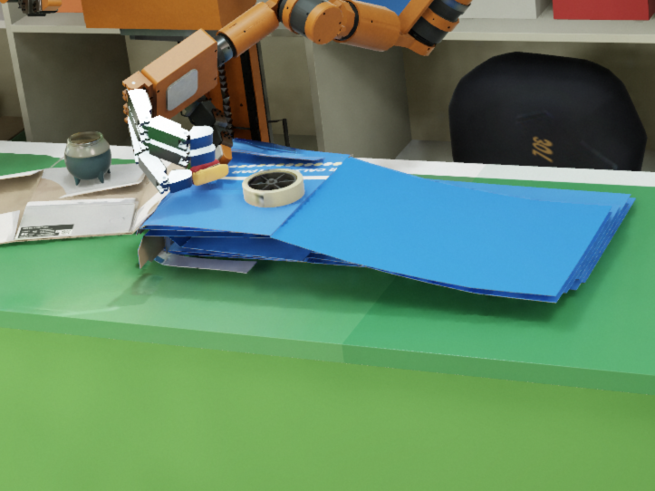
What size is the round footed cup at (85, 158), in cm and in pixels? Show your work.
Actual size ≈ 8.1 cm
Edges: (64, 158), (111, 158)
Apparent size = 111 − 64 = 47 px
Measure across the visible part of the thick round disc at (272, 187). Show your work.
Actual size ≈ 9.1 cm
Edges: (242, 192), (303, 183)
Apparent size = √((303 − 242)² + (192 − 183)²) = 62 px
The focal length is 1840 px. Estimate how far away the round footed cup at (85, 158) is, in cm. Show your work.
Depth = focal length × actual size ÷ apparent size = 1840 × 8.1 ÷ 47 = 317.1 cm
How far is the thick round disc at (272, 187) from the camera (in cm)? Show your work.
Depth = focal length × actual size ÷ apparent size = 1840 × 9.1 ÷ 62 = 270.1 cm
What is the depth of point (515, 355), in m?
2.44
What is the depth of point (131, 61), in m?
4.78
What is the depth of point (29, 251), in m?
2.99
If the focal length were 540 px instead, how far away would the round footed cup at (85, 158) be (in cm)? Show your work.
Depth = focal length × actual size ÷ apparent size = 540 × 8.1 ÷ 47 = 93.1 cm
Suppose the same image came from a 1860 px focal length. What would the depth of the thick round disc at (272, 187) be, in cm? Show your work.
Depth = focal length × actual size ÷ apparent size = 1860 × 9.1 ÷ 62 = 273.0 cm
